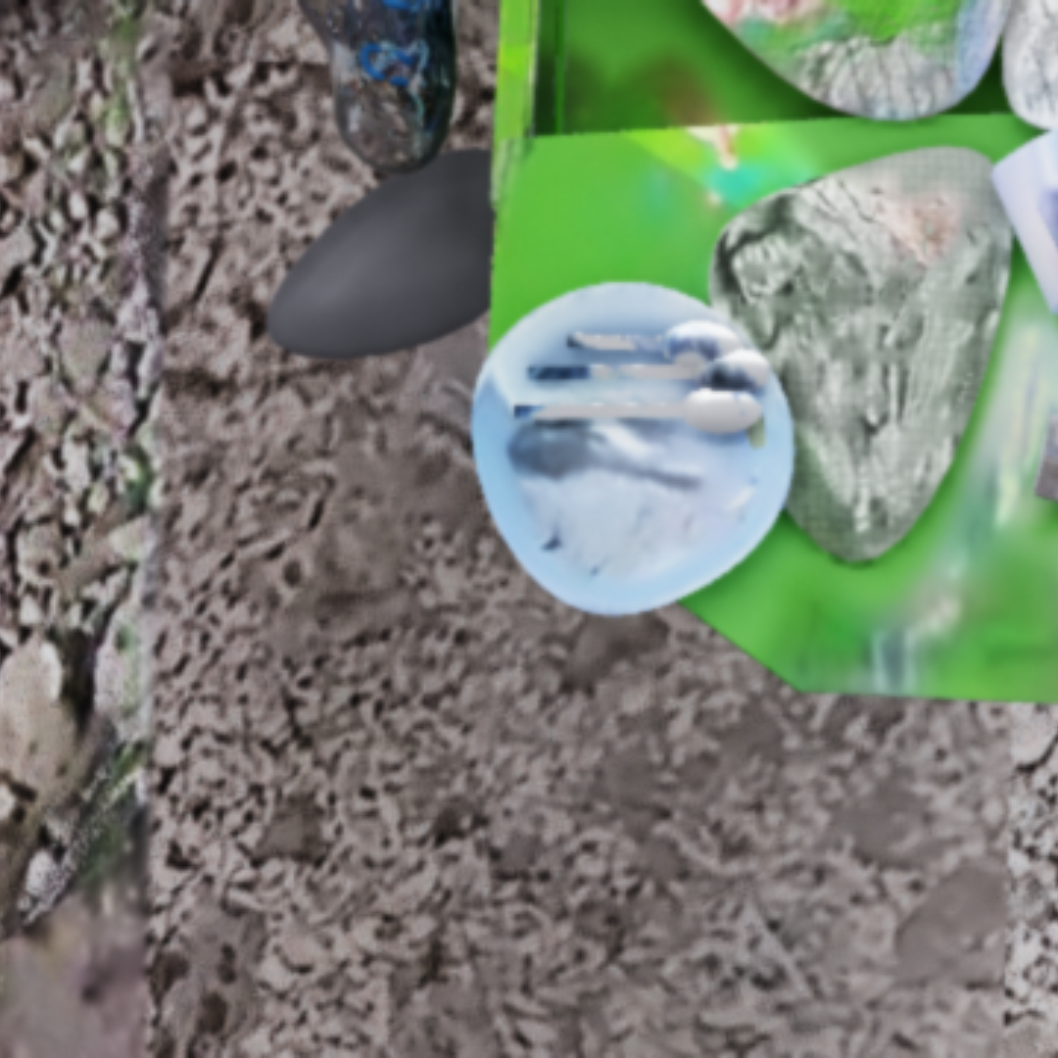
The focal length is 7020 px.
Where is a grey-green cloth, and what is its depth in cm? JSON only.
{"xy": [847, 315], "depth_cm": 449.9}
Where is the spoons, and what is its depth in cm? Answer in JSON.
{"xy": [730, 401], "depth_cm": 449.0}
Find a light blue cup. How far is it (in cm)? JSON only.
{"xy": [1056, 207], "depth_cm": 445.3}
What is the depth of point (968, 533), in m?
4.523
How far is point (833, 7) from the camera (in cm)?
449.2
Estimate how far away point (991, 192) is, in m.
4.524
